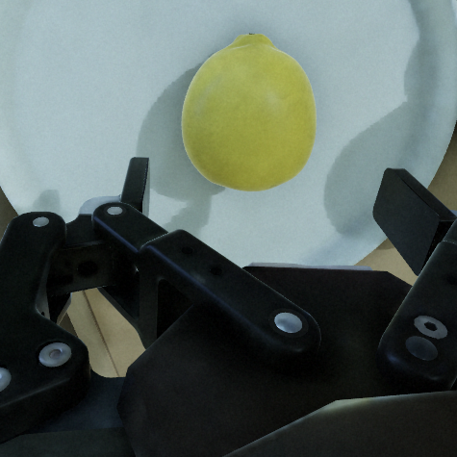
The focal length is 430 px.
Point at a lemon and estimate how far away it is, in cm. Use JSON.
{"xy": [255, 96], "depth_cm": 18.8}
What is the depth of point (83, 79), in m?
0.24
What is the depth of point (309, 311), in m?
0.09
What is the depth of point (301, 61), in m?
0.23
